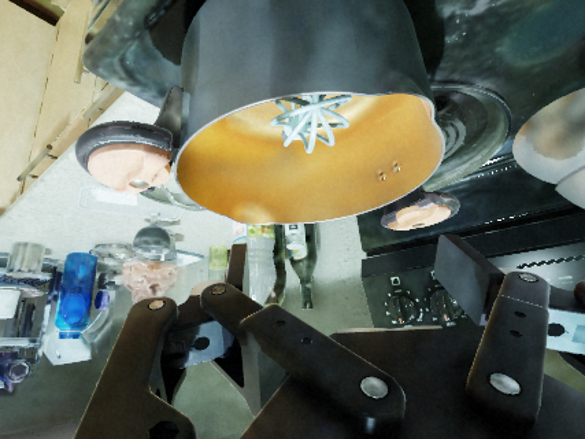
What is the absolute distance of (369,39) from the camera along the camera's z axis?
21.8 cm

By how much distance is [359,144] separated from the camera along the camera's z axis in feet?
1.33

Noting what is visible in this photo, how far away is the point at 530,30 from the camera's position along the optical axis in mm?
346

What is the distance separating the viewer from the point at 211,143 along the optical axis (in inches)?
14.65

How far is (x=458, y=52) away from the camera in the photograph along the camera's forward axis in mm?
363

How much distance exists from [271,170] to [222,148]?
0.07 meters

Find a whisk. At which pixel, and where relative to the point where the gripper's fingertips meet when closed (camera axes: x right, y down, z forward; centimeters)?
(295,131), offset (-2.0, -6.7, 4.0)

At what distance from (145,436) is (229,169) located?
0.34m

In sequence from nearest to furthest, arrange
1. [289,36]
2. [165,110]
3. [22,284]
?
[289,36], [165,110], [22,284]

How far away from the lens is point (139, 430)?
0.207 ft

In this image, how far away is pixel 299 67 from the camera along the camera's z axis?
0.658ft

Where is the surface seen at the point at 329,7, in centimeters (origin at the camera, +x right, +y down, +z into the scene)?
(2.3, -13.6, 22.0)

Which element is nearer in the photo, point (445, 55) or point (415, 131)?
point (415, 131)

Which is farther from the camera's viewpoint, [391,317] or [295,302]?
[295,302]

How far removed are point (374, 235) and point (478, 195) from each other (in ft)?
0.66

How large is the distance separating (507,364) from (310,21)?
0.692ft

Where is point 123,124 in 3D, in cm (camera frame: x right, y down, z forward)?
(-9.9, -5.6, 19.2)

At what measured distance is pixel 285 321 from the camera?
8.7 centimetres
